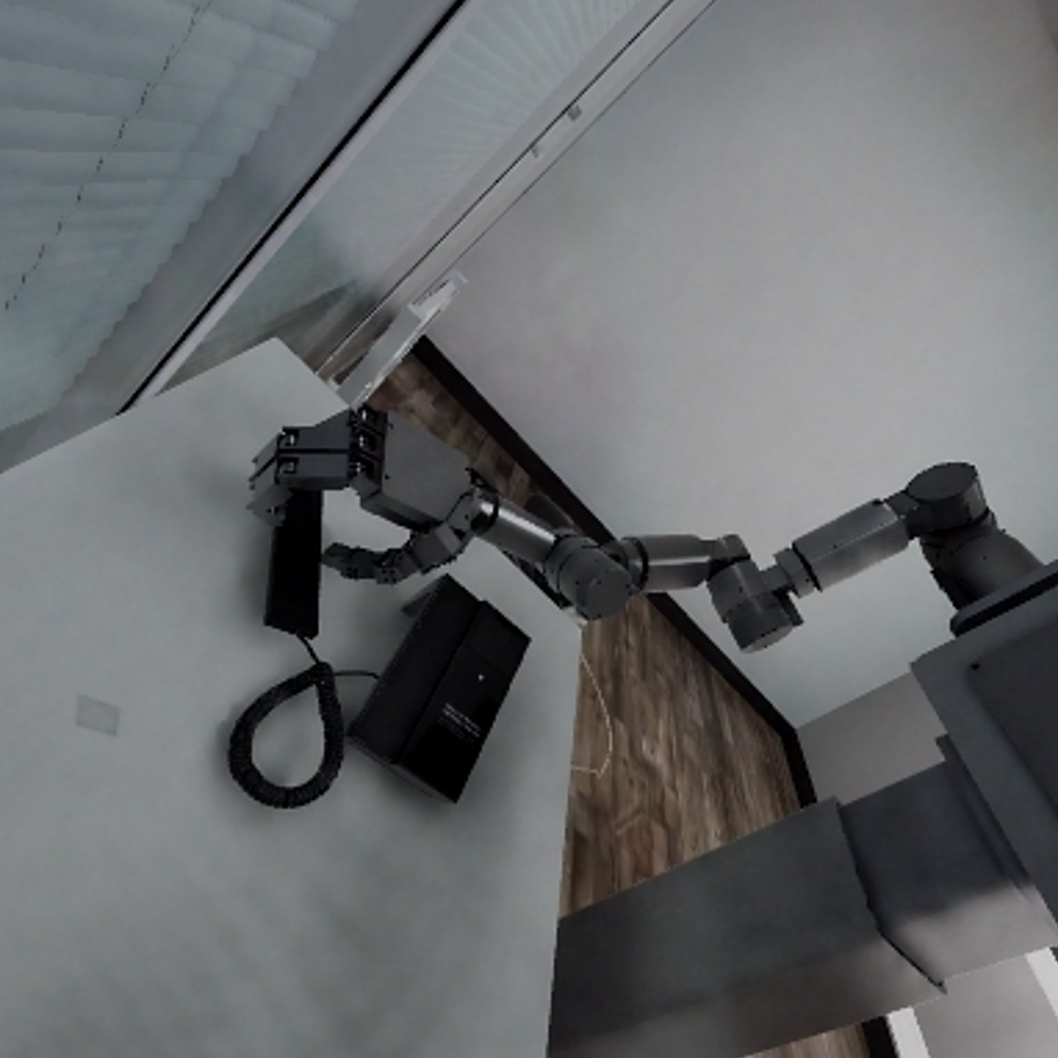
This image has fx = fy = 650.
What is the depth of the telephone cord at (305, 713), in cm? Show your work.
Real size ≈ 12.4 cm
Edge pixels: (258, 802), (331, 665)
Apparent size = √((331 - 258)² + (802 - 665)²) = 155 px
Distance from the camera = focal length × real size / apparent size = 650 × 12.4 / 155 = 52.0 cm
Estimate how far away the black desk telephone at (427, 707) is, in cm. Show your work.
Real size ≈ 19.4 cm
Edge pixels: (397, 774), (478, 598)
Apparent size = √((478 - 397)² + (774 - 598)²) = 194 px
Distance from the camera = focal length × real size / apparent size = 650 × 19.4 / 194 = 65.0 cm
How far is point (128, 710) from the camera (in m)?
0.45
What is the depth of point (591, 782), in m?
2.23
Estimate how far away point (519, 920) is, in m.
0.61
